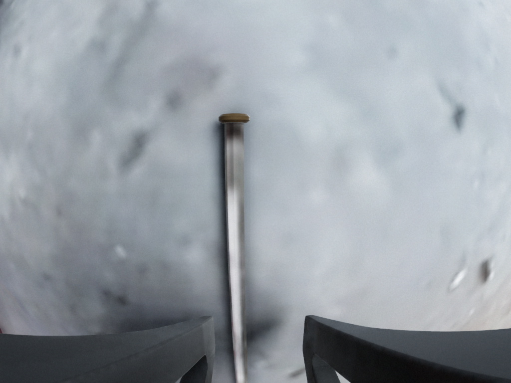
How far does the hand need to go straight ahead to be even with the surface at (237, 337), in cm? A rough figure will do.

1

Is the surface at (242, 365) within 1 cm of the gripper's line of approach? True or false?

false

